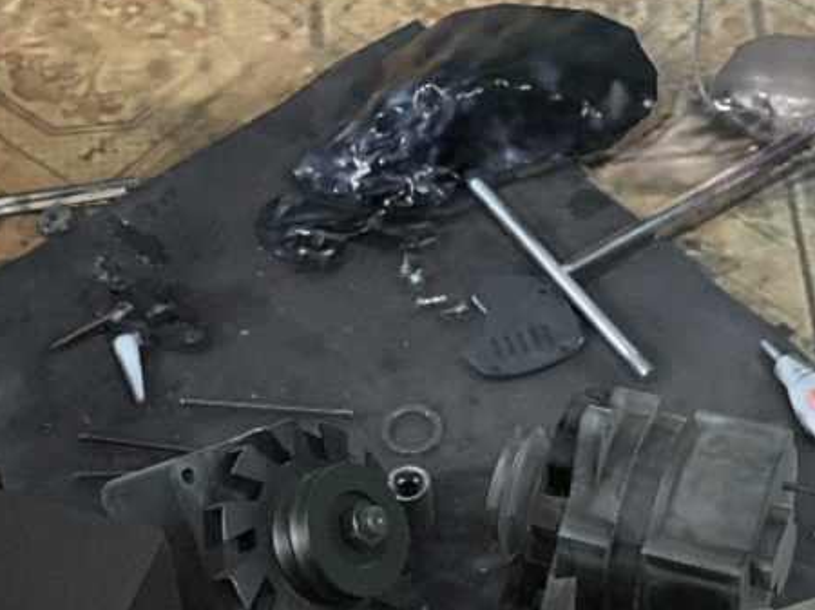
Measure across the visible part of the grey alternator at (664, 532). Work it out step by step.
True span ≈ 17.6 cm
Endpoints: (487, 487), (789, 565)
Span in the image = √((789 − 487)² + (565 − 487)²) = 312 px
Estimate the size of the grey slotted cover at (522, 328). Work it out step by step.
True span ≈ 6.0 cm
Endpoints: (483, 326), (581, 331)
Span in the image = √((581 − 483)² + (331 − 326)²) = 98 px
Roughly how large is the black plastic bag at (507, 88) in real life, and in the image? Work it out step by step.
True span ≈ 24.0 cm
Endpoints: (299, 157), (641, 44)
Span in the image = √((641 − 299)² + (157 − 44)²) = 360 px
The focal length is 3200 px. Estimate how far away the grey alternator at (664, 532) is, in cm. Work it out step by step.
Distance = focal length × true span / span in the image = 3200 × 17.6 / 312 = 180.5 cm
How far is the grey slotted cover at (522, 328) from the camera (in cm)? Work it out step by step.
Distance = focal length × true span / span in the image = 3200 × 6.0 / 98 = 195.9 cm
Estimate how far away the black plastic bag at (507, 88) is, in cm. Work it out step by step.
Distance = focal length × true span / span in the image = 3200 × 24.0 / 360 = 213.3 cm
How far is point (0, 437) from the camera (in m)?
1.908
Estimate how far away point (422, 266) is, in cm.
201.4
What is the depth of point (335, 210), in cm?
203.4
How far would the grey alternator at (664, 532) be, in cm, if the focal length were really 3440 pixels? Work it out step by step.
Distance = focal length × true span / span in the image = 3440 × 17.6 / 312 = 194.1 cm
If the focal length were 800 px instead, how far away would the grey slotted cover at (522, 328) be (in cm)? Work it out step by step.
Distance = focal length × true span / span in the image = 800 × 6.0 / 98 = 49.0 cm
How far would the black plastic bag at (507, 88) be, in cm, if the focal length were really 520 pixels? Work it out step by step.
Distance = focal length × true span / span in the image = 520 × 24.0 / 360 = 34.7 cm
